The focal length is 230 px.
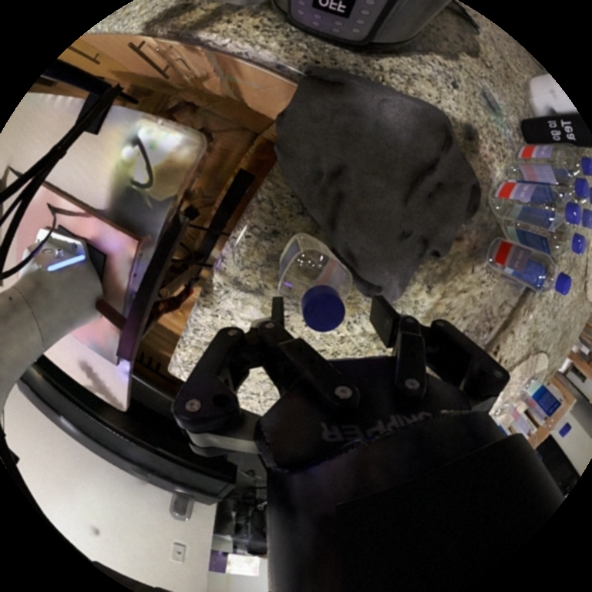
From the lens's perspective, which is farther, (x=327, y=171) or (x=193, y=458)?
(x=193, y=458)

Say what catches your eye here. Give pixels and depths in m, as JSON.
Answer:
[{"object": "clear water bottle", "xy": [311, 253], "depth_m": 0.194}, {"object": "gray towel", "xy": [354, 186], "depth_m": 0.247}]

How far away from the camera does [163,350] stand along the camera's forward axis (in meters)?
1.39

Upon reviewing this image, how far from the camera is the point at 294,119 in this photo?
24.0 centimetres

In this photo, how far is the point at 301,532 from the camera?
26mm

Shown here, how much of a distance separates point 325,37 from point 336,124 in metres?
0.15

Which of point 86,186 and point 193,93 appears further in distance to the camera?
point 193,93

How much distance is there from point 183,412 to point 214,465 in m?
1.18

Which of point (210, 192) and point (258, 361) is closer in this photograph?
point (258, 361)

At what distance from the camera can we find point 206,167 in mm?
983

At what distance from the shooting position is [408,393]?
0.07 metres

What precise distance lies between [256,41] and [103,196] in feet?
1.11

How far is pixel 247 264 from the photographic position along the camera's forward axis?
0.33 meters

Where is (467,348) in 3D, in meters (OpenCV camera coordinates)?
(0.084, 0.026, 0.091)

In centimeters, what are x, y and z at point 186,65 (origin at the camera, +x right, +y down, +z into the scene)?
(-29.0, -61.2, 34.9)

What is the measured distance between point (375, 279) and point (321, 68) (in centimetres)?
30.7

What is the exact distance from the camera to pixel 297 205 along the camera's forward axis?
0.30 meters

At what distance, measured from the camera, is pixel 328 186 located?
0.866ft
